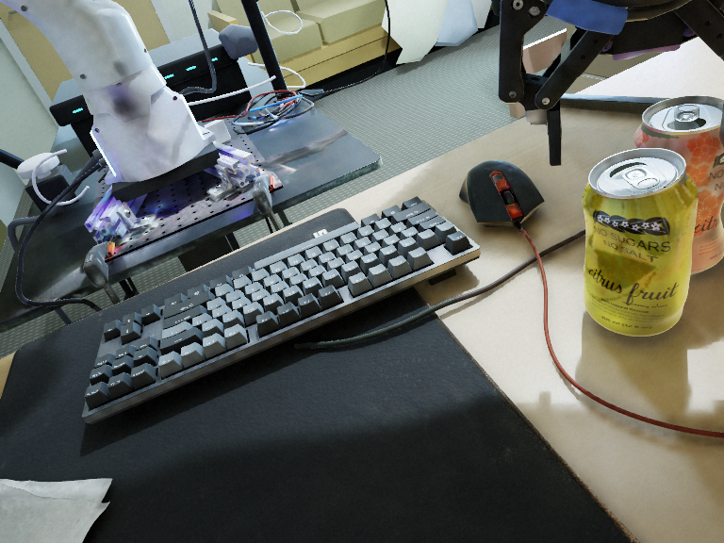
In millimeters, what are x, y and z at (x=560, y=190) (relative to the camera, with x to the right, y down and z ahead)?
(207, -84, 545)

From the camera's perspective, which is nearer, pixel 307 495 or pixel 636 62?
pixel 307 495

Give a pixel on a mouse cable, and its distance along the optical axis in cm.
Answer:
(721,435), 29.0 cm

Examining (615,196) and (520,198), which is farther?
(520,198)

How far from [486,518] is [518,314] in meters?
0.172

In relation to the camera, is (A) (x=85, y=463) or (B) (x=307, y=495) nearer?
(B) (x=307, y=495)

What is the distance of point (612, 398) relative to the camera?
33.8cm

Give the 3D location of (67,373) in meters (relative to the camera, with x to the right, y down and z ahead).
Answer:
(-0.292, 0.101, 0.517)

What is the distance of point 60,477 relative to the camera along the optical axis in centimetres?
40.9

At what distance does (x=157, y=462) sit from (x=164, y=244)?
425 millimetres

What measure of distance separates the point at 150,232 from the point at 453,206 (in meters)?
0.473

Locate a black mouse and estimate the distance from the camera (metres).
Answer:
(494,196), 0.519 metres

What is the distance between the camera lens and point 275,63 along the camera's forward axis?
1.118 metres

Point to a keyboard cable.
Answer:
(387, 329)

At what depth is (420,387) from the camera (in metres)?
0.383

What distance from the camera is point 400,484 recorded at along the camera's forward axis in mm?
327

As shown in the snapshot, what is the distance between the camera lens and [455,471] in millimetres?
323

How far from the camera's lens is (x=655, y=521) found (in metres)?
0.274

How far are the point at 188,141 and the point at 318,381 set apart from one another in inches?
21.46

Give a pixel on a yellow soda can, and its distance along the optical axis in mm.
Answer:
(635,278), 331 mm

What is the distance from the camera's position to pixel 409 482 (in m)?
0.326
